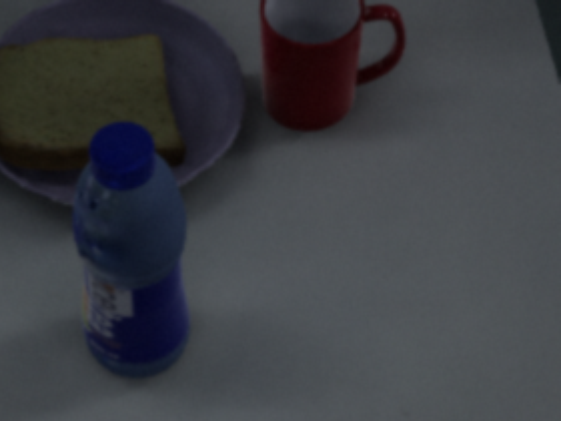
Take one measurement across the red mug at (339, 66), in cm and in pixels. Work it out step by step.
Physical size ~ 10.0 cm
Edges: (260, 66), (396, 66)
Size in pixels = 396 - 260 = 136 px
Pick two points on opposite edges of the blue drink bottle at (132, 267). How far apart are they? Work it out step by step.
Physical size ~ 6.3 cm
Edges: (84, 272), (182, 262)
Size in pixels = sqrt((182 - 84)**2 + (272 - 262)**2) = 99 px
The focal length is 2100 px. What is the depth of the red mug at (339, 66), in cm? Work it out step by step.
Depth = focal length * physical size / size in pixels = 2100 * 10.0 / 136 = 154.4 cm
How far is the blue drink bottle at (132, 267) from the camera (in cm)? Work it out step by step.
Depth = focal length * physical size / size in pixels = 2100 * 6.3 / 99 = 133.6 cm
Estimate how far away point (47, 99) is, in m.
1.516
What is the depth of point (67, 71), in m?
1.532
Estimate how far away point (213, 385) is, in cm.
141.6
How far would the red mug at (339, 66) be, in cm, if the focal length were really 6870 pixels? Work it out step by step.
Depth = focal length * physical size / size in pixels = 6870 * 10.0 / 136 = 505.1 cm
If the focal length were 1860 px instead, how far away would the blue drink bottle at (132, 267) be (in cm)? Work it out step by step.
Depth = focal length * physical size / size in pixels = 1860 * 6.3 / 99 = 118.4 cm
